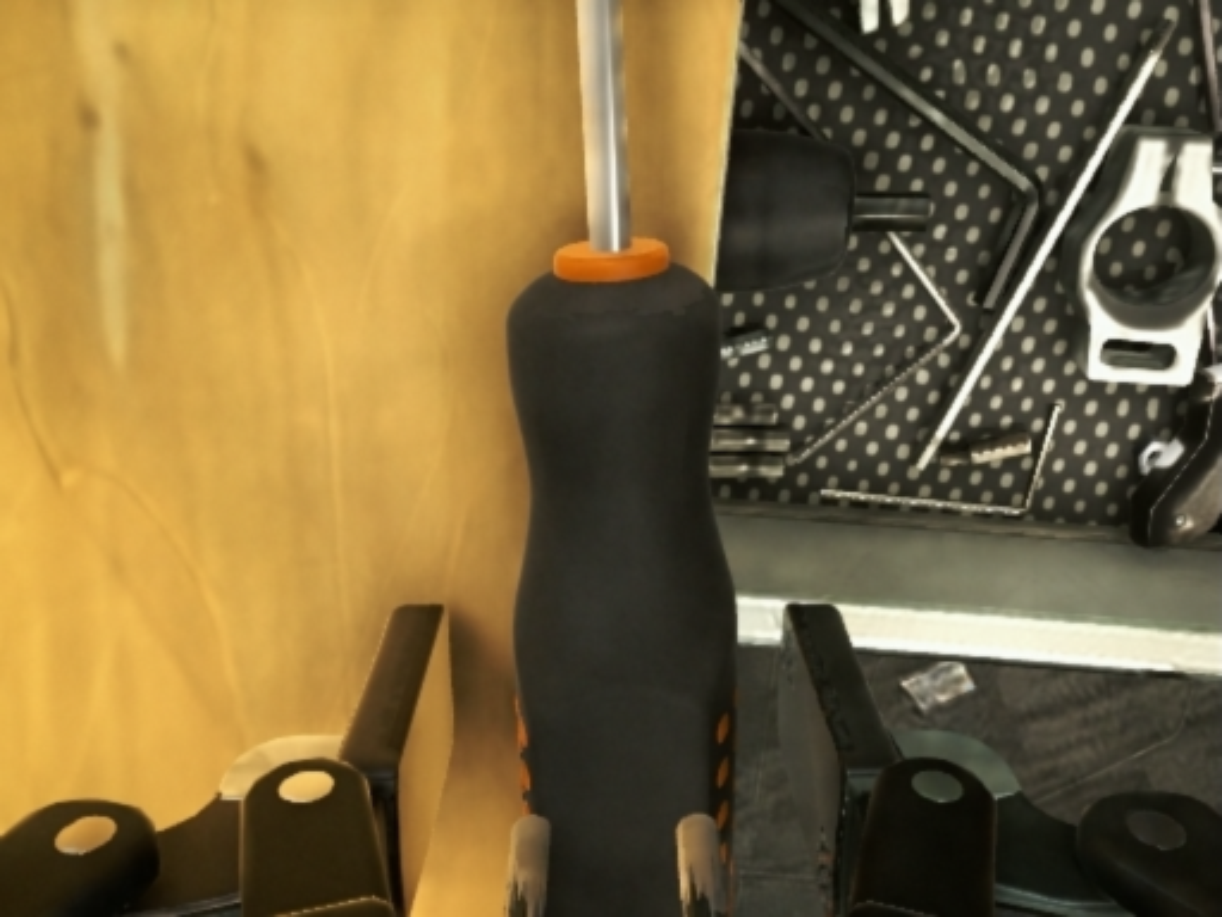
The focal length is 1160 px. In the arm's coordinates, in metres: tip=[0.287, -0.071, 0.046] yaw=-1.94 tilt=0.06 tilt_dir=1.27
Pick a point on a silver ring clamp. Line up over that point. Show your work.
Silver ring clamp: pixel (1165, 316)
Spot straight below the gripper: (622, 593)
Offset right in the image ≈ 0.110 m
Offset up in the image ≈ 0.021 m
Image right, in the arm's axes = (cos(yaw), sin(yaw)) = (cos(-1.94), sin(-1.94)) = (-0.361, -0.933)
Image up, in the arm's axes = (-sin(yaw), cos(yaw)) = (0.933, -0.361)
Move = offset right × image right + offset up × image up = 0.110 × (-0.361, -0.933) + 0.021 × (0.933, -0.361) = (-0.020, -0.110) m
New position = tip + move = (0.287, -0.071) + (-0.020, -0.110) = (0.267, -0.181) m
Length of the move = √((-0.020)² + (-0.110)²) = 0.112 m
Lined up before moving (within 0.02 m)? 0.112 ≥ 0.02, so no
